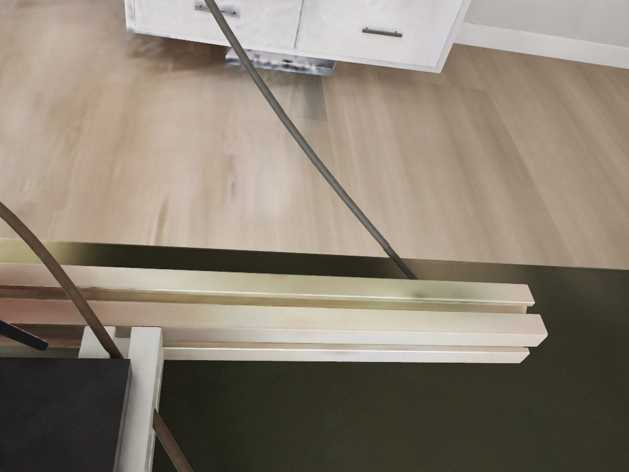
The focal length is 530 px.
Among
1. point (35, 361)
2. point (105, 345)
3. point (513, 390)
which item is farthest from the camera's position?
point (513, 390)

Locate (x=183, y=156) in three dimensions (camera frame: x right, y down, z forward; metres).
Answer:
(-0.369, -0.225, 1.490)

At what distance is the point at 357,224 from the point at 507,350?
1.124 m

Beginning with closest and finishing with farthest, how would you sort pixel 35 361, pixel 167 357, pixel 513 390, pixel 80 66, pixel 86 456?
1. pixel 86 456
2. pixel 35 361
3. pixel 167 357
4. pixel 513 390
5. pixel 80 66

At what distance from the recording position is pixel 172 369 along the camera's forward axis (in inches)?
11.82

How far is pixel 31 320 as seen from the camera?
0.864ft

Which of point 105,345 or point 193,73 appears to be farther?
point 193,73

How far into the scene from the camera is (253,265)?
359mm

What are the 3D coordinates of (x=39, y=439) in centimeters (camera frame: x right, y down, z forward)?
(-11.2, 8.3, 21.5)

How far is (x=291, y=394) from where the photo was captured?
0.303 metres

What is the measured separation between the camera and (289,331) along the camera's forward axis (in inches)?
11.38

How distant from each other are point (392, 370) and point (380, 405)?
25 millimetres

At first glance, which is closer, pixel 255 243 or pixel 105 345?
pixel 105 345

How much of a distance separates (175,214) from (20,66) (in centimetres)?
75.7

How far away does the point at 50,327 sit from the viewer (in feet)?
0.873

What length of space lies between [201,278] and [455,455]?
0.175m

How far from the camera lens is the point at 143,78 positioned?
5.528 feet

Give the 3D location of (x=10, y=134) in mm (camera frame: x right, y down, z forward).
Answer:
(-815, -273, 1413)

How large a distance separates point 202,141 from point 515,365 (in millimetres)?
1338

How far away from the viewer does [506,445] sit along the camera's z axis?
307 mm

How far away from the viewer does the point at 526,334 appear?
31.6cm

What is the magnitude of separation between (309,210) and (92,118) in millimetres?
685

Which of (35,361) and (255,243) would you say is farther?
(255,243)
